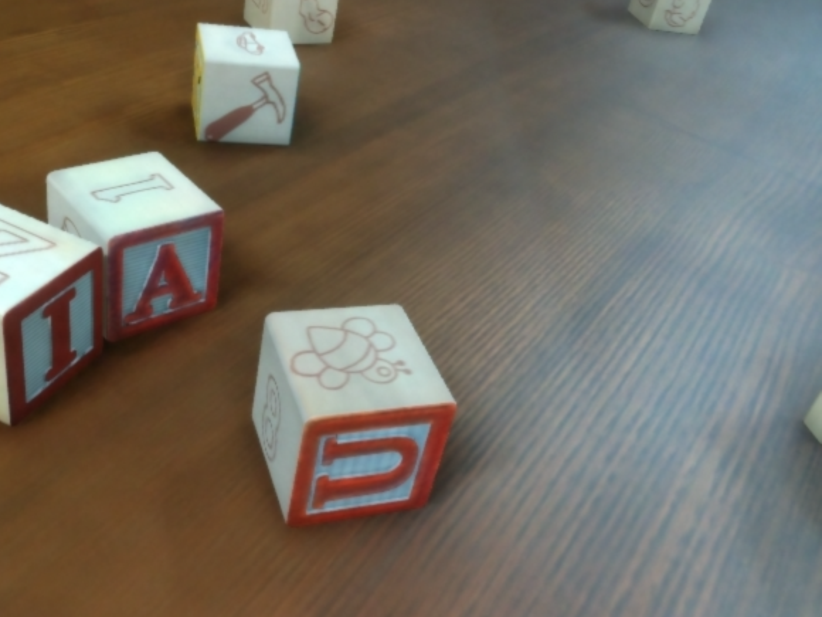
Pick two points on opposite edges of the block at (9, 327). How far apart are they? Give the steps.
Physical size ≈ 4.6 cm
Edge pixels: (9, 208), (9, 425)
Size in the image = 425 − 208 = 217 px
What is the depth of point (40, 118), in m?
0.286
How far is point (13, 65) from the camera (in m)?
0.313
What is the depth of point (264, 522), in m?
0.173
